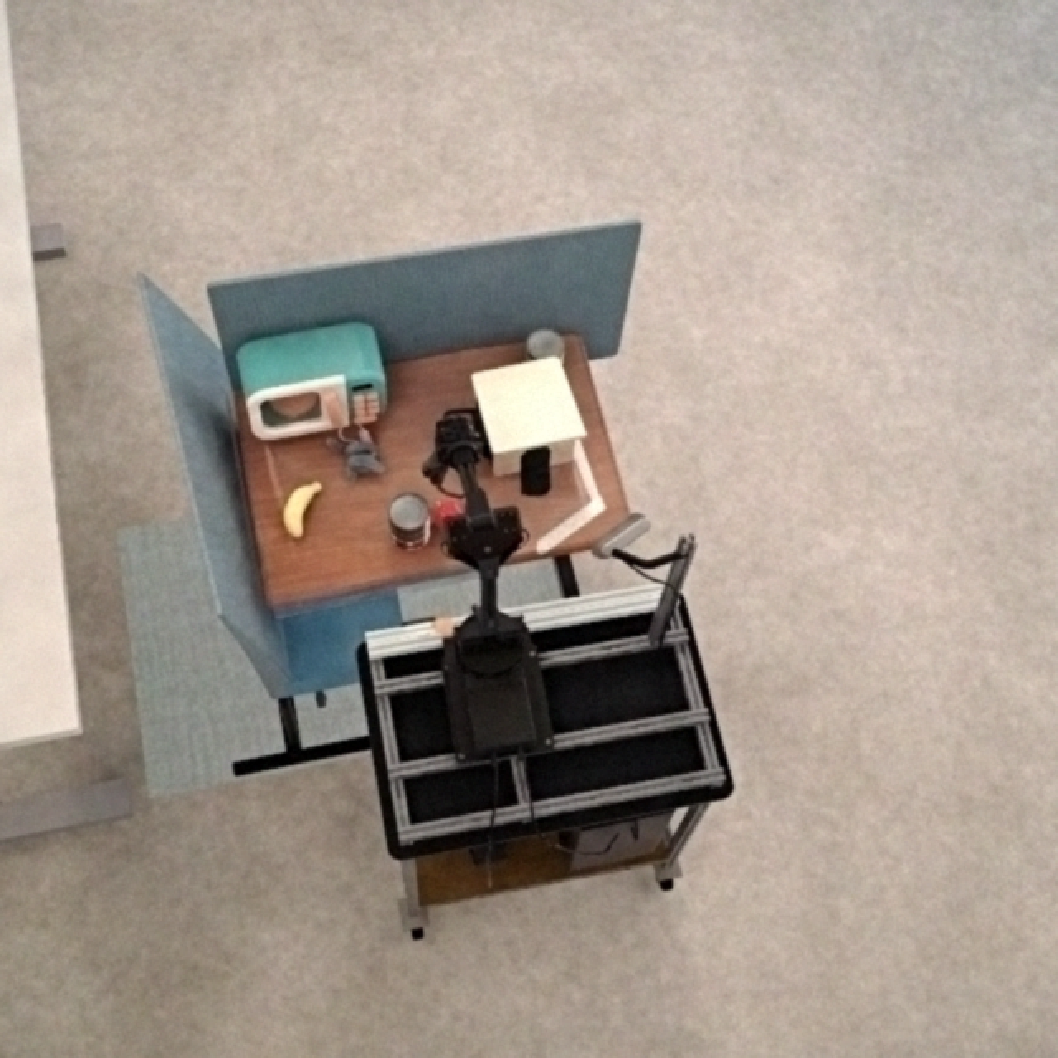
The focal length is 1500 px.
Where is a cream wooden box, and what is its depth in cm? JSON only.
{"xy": [543, 424], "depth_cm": 235.0}
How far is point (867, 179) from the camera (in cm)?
354.9
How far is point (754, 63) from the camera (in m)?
3.69
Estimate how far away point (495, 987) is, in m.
2.72
